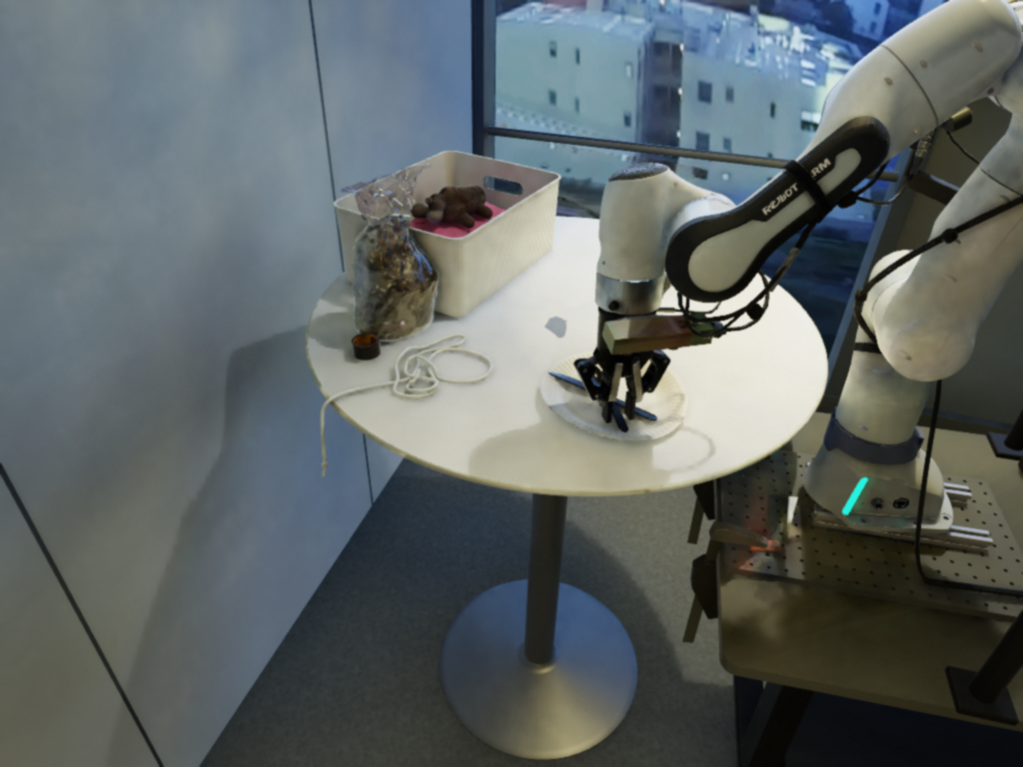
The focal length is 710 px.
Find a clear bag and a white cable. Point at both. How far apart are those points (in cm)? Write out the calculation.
Clear bag: at (379, 257), depth ≈ 114.3 cm
White cable: at (412, 382), depth ≈ 109.8 cm
Difference across the image ≈ 21.0 cm
Depth difference = 114.3 - 109.8 = 4.5 cm
Total distance = sqrt(difference across the image^2 + depth difference^2) = sqrt(21.0^2 + 4.5^2) = 21.5 cm
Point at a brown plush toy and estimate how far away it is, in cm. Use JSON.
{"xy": [450, 201], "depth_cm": 135.9}
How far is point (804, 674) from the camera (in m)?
0.943
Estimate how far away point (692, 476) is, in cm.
95.5
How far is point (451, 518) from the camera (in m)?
2.353
